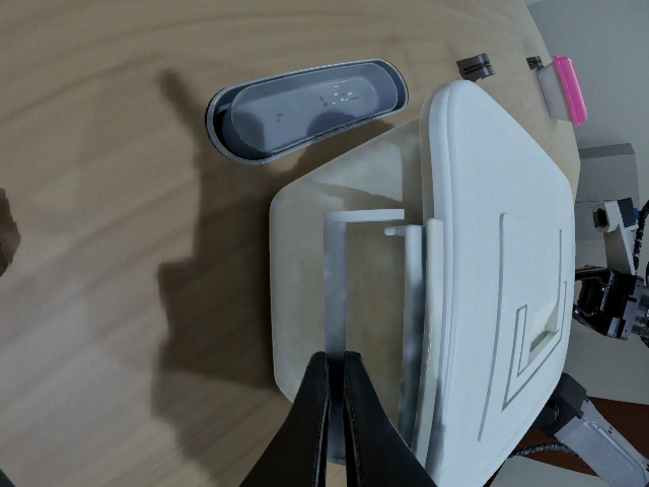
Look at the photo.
Farther one, the pink lidded storage box at (566, 102) or the grey clip at (469, 72)? The pink lidded storage box
How far back from the lens is the white box lid at (489, 208)? 3.7 inches
What's the straight distance from the white box lid at (489, 208) over to the grey clip at (469, 72)? 15.8 inches
How far is the grey oval tray at (282, 111) from where the picture was taken? 9.5 inches
What is the distance between the camera and the point at (410, 417)? 3.1 inches
camera to the point at (76, 145) longer than camera to the point at (242, 360)? No
What is the depth value of the point at (394, 380)? 3.9 inches
